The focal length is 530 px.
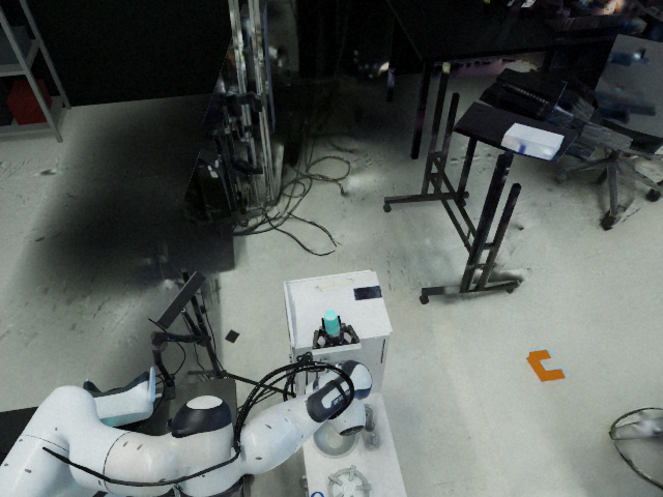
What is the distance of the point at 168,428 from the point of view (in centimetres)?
98.6

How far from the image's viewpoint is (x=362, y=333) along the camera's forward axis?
5.262ft

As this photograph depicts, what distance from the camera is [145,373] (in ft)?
4.697

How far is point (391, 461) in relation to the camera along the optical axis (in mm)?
1726

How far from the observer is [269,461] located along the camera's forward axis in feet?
3.325

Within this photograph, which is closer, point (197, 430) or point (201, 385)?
point (197, 430)

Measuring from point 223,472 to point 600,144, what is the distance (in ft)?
7.042

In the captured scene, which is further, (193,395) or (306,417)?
(193,395)

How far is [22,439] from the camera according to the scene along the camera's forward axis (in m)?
1.020

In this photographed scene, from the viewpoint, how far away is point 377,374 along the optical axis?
1.783 m

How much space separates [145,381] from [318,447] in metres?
0.643

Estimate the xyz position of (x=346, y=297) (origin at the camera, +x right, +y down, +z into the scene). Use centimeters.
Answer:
(4.8, 15.8, 169.2)

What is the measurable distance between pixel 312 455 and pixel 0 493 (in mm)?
978

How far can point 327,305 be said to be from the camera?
1.671 m

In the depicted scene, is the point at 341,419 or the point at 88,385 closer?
the point at 341,419

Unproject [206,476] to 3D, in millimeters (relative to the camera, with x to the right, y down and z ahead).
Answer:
(-232, 425, 982)

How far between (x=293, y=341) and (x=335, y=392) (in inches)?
15.58

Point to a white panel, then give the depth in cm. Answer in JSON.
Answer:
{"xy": [291, 331], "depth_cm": 157.1}
